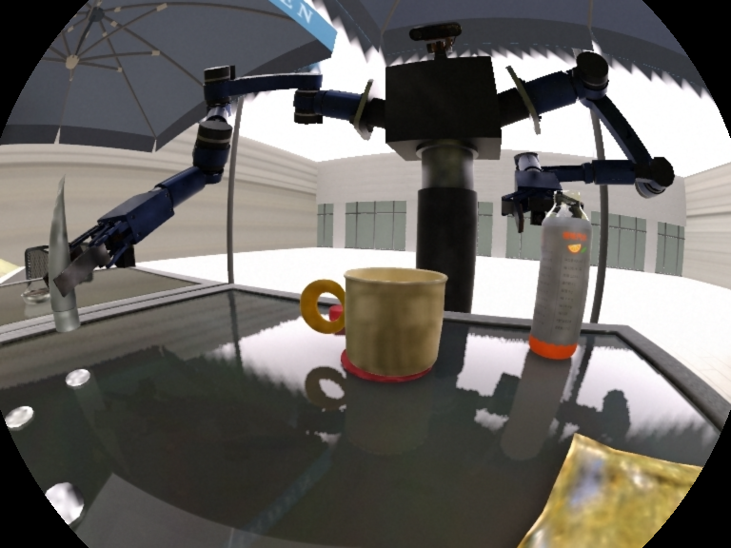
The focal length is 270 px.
the beige mug at (394, 332) depth (centimeters) = 19.8
the grey drink bottle at (563, 333) observed depth (centimeters) = 21.2
the grey drink bottle at (563, 333) to the grey tube at (62, 303) dist (centimeters) = 51.1
